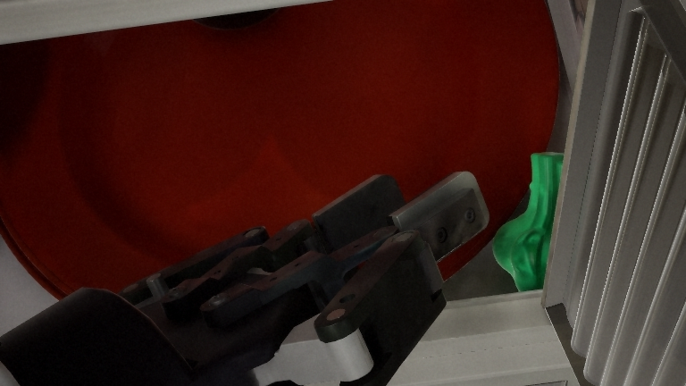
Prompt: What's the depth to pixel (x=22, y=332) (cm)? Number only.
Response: 32.5

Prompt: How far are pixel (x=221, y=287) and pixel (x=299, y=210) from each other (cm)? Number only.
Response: 13.8

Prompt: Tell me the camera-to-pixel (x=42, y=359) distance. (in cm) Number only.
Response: 31.2

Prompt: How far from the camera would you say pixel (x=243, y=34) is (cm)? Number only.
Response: 56.2

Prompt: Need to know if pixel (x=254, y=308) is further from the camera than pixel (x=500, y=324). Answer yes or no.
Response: no

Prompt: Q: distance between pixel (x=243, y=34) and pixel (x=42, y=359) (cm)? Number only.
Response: 27.9

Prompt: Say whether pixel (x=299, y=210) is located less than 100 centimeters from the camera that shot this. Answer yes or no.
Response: yes

